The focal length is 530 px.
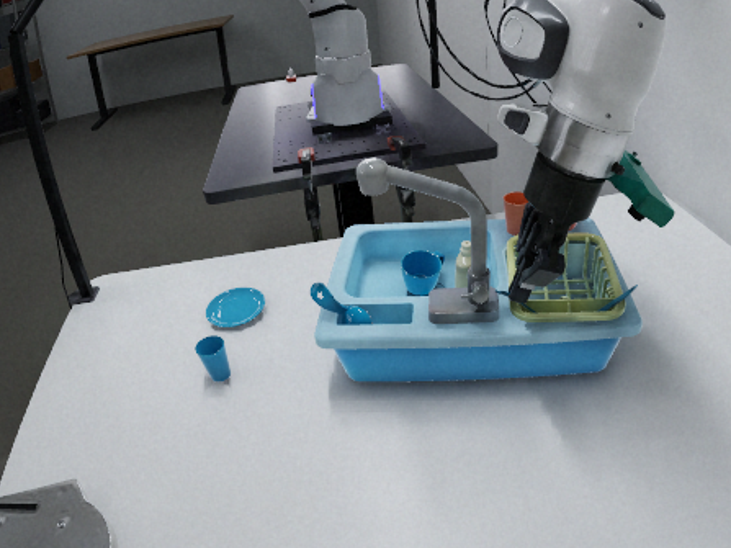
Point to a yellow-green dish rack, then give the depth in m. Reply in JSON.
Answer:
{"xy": [545, 311], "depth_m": 0.613}

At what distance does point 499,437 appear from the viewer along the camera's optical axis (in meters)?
0.58

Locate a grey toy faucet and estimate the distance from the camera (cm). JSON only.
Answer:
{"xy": [484, 306], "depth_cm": 60.0}

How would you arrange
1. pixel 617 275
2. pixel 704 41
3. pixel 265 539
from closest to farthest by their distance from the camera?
pixel 265 539 → pixel 617 275 → pixel 704 41

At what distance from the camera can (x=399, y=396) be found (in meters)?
0.65

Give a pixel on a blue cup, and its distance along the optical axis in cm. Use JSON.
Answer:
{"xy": [416, 272], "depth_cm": 78.9}

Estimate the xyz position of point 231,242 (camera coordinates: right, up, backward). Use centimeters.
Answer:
(-61.4, 13.2, -238.0)

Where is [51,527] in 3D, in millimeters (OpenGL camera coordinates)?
(-365, -293, -494)

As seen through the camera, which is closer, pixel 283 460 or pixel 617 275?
pixel 283 460

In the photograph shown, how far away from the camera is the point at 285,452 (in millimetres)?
600

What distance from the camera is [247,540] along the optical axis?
505mm

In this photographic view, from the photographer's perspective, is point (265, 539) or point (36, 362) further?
point (36, 362)

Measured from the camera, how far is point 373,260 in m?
0.84

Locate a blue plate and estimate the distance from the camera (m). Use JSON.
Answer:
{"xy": [249, 301], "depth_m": 0.850}

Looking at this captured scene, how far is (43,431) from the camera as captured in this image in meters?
0.64

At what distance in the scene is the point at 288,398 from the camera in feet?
2.21

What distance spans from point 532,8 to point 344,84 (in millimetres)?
645

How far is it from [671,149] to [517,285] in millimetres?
640

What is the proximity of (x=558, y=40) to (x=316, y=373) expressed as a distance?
50.5cm

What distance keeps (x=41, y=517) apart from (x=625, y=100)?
0.76m

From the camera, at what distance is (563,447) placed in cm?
54.9
